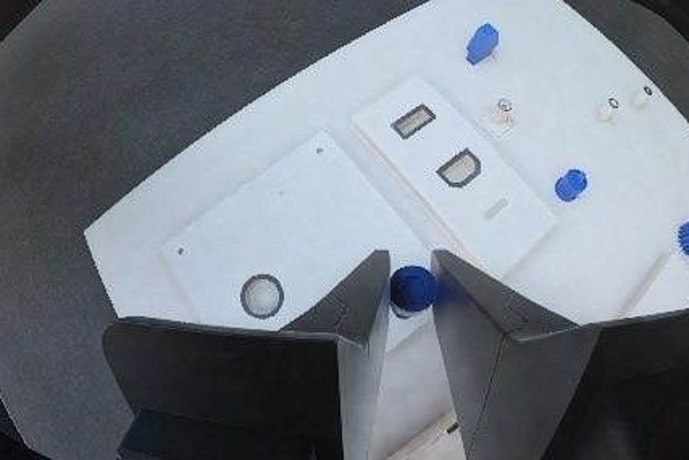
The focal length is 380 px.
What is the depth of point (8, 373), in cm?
17.2
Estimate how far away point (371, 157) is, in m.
0.207
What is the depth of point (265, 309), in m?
0.181
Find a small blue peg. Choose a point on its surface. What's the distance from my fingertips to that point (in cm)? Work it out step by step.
Where the fingertips would meet: pixel (404, 267), depth ≈ 10.9 cm
Small blue peg: pixel (420, 284), depth ≈ 10.2 cm
Forward = object depth - fingertip depth = 10.2 - 10.9 = -0.7 cm
Right of the fingertips ≈ 0.4 cm
Down from the fingertips ≈ 0.4 cm
Straight-line distance = √(forward² + right² + down²) = √((-0.7)² + 0.4² + 0.4²) = 0.9 cm
